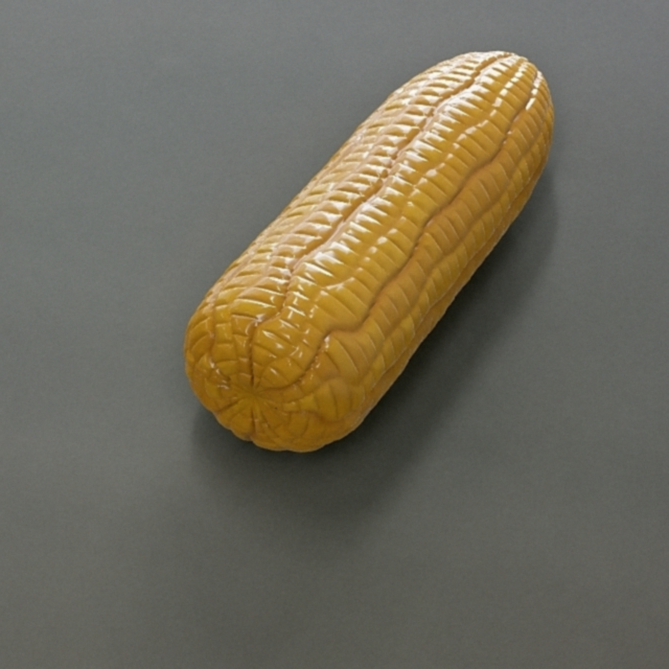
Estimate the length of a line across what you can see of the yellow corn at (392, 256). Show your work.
Real size ~ 4.3 cm
Edges: (305, 186), (450, 303)
Apparent size = sqrt((450 - 305)**2 + (303 - 186)**2) = 186 px
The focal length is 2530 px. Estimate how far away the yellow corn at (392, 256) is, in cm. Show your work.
Distance from the camera = focal length * real size / apparent size = 2530 * 4.3 / 186 = 58.5 cm
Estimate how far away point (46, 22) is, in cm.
66.0
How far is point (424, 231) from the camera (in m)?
0.57
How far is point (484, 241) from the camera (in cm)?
59.1
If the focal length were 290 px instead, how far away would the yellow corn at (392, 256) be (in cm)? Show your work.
Distance from the camera = focal length * real size / apparent size = 290 * 4.3 / 186 = 6.7 cm
